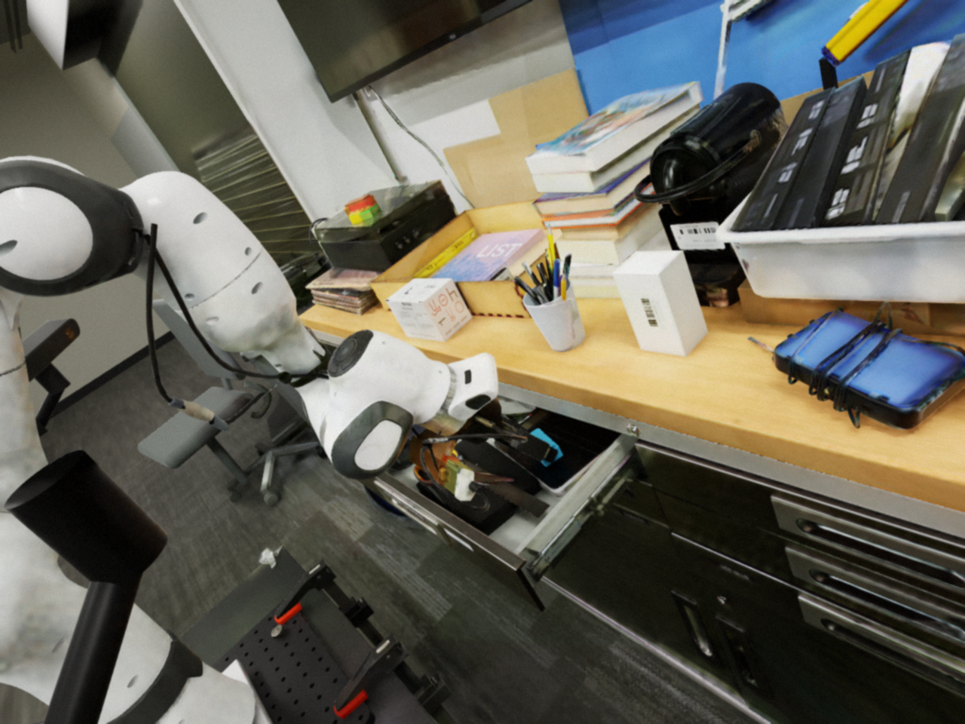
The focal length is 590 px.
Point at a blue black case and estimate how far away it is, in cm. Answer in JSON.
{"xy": [883, 371], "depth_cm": 54.6}
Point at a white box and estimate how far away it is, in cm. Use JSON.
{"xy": [675, 306], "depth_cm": 72.9}
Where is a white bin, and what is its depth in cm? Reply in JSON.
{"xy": [896, 248], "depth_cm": 54.6}
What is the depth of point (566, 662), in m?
1.541
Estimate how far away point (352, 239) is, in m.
1.613
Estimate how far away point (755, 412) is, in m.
0.627
